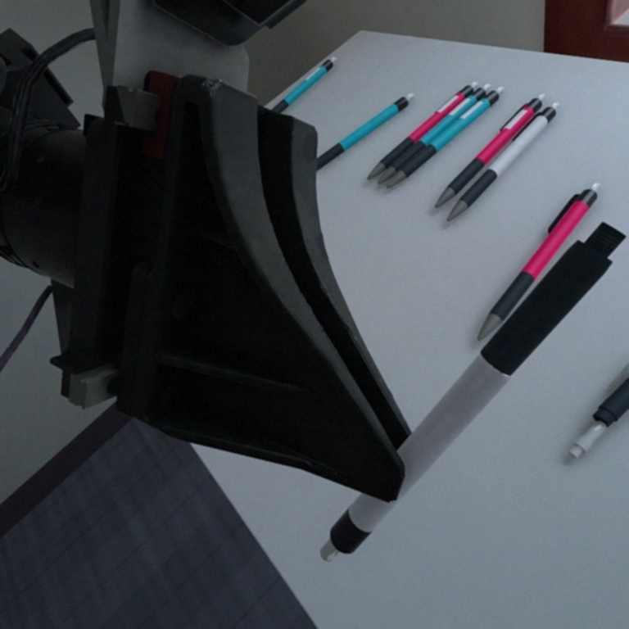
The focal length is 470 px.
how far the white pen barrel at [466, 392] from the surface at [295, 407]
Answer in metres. Roughly 0.049 metres
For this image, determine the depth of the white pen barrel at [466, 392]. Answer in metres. Roughly 0.123 metres
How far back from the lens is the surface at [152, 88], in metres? Roughly 0.121 metres
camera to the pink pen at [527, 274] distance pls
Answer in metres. Roughly 0.285 metres
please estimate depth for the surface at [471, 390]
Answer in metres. Roughly 0.123 metres
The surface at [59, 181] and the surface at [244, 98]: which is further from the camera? The surface at [59, 181]
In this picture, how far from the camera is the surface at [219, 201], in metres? Roughly 0.118 metres
